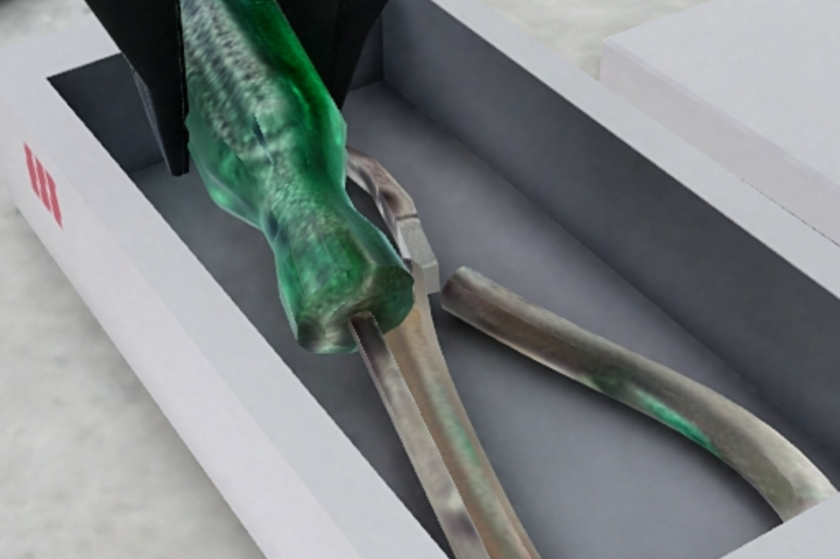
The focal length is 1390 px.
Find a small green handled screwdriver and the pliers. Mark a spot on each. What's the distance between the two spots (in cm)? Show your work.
Small green handled screwdriver: at (253, 81), depth ≈ 23.2 cm
Pliers: at (707, 413), depth ≈ 22.0 cm
Gap across the image ≈ 9.1 cm
Depth gap = 23.2 − 22.0 = 1.2 cm
Straight-line distance = √(gap across the image² + depth gap²) = √(9.1² + 1.2²) = 9.2 cm
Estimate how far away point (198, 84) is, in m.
0.238
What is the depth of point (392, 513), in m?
0.183
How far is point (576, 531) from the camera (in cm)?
21.4
